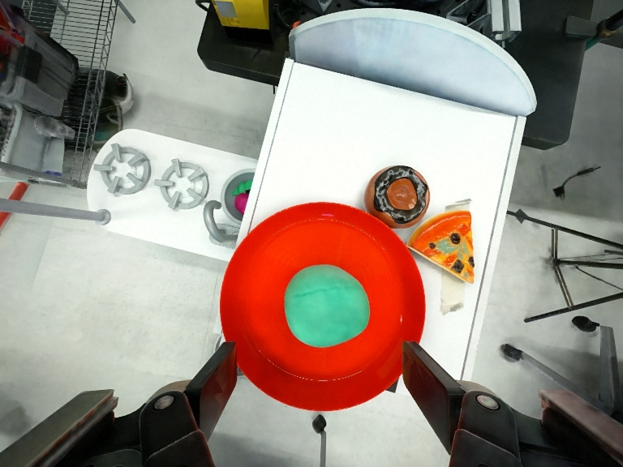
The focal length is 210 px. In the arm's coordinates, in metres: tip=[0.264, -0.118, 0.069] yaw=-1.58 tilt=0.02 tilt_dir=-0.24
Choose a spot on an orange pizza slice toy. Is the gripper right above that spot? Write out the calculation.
Orange pizza slice toy: at (447, 240)
Where the gripper would land: (317, 332)
Gap right in the image ≈ 0.122 m
Gap up in the image ≈ 0.062 m
Image right, in the arm's axes = (cos(yaw), sin(yaw)) = (cos(-1.58), sin(-1.58)) = (-0.009, -1.000)
Image up, in the arm's axes = (-sin(yaw), cos(yaw)) = (1.000, -0.009)
Move = gap right * image right + gap up * image up = 0.122 * (-0.009, -1.000) + 0.062 * (1.000, -0.009) = (0.061, -0.123) m
Target = tip + move = (0.264, -0.118) + (0.061, -0.123) = (0.325, -0.241) m
Length of the move = sqrt(0.061^2 + (-0.123)^2) = 0.137 m
Lined up (within 0.02 m)? 0.137 >= 0.02, so no
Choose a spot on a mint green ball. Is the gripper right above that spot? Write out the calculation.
Mint green ball: at (344, 310)
Where the gripper would land: (317, 332)
Gap right in the image ≈ 0.018 m
Gap up in the image ≈ 0.015 m
Image right, in the arm's axes = (cos(yaw), sin(yaw)) = (cos(-1.58), sin(-1.58)) = (-0.009, -1.000)
Image up, in the arm's axes = (-sin(yaw), cos(yaw)) = (1.000, -0.009)
Move = gap right * image right + gap up * image up = 0.018 * (-0.009, -1.000) + 0.015 * (1.000, -0.009) = (0.015, -0.018) m
Target = tip + move = (0.264, -0.118) + (0.015, -0.018) = (0.279, -0.136) m
Length of the move = sqrt(0.015^2 + (-0.018)^2) = 0.023 m
Lined up (within 0.02 m)? 0.023 >= 0.02, so no
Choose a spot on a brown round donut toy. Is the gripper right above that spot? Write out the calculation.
Brown round donut toy: at (404, 190)
Where the gripper would land: (317, 332)
Gap right in the image ≈ 0.082 m
Gap up in the image ≈ 0.109 m
Image right, in the arm's axes = (cos(yaw), sin(yaw)) = (cos(-1.58), sin(-1.58)) = (-0.009, -1.000)
Image up, in the arm's axes = (-sin(yaw), cos(yaw)) = (1.000, -0.009)
Move = gap right * image right + gap up * image up = 0.082 * (-0.009, -1.000) + 0.109 * (1.000, -0.009) = (0.108, -0.083) m
Target = tip + move = (0.264, -0.118) + (0.108, -0.083) = (0.372, -0.201) m
Length of the move = sqrt(0.108^2 + (-0.083)^2) = 0.136 m
Lined up (within 0.02 m)? 0.136 >= 0.02, so no
